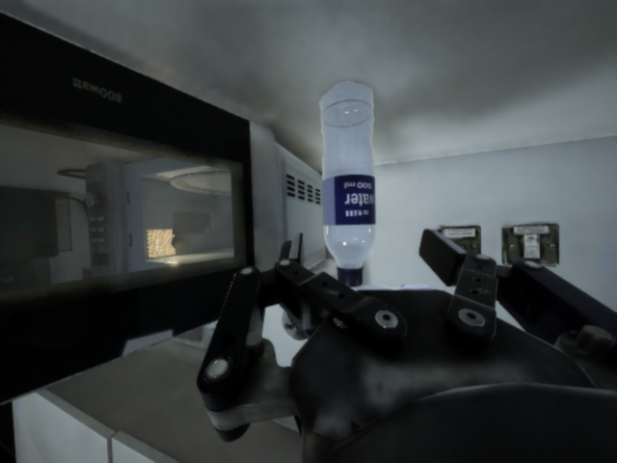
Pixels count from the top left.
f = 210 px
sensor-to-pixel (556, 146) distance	0.404 meters
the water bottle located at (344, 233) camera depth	0.223 meters
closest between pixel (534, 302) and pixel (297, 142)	pixel (534, 302)
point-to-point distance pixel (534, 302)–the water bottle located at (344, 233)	0.148 meters
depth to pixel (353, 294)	0.077 meters
